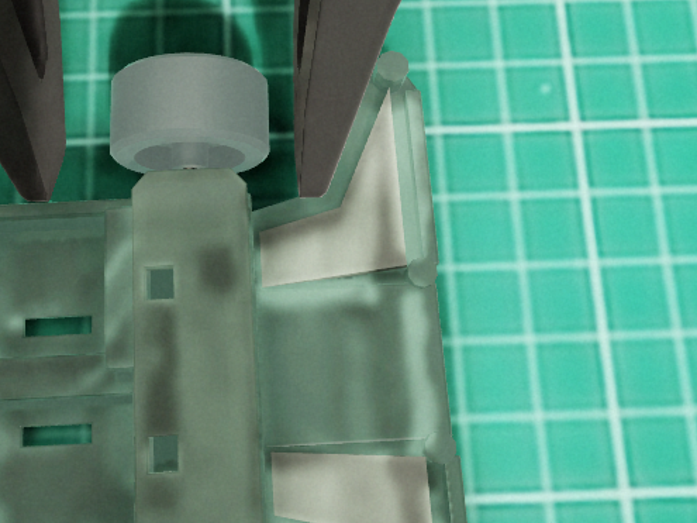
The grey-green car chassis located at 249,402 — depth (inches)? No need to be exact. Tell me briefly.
It's about 4 inches away.

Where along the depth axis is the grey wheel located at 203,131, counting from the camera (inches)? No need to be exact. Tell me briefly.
That's 4 inches.

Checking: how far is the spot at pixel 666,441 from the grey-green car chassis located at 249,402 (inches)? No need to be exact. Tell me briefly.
I get 2 inches.

